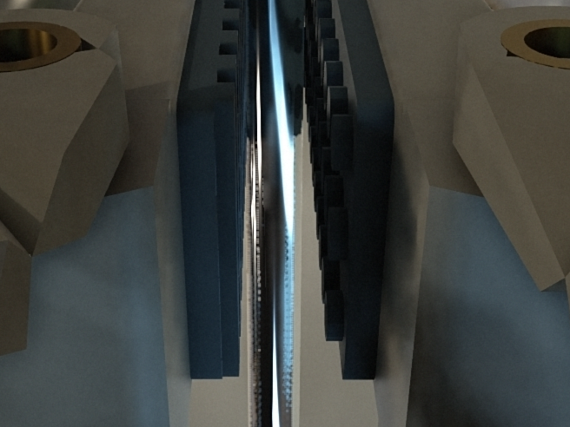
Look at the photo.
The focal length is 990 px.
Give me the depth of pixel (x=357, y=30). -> 6.2 cm.
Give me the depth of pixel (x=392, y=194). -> 5.3 cm.
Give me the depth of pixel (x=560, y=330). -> 4.4 cm.
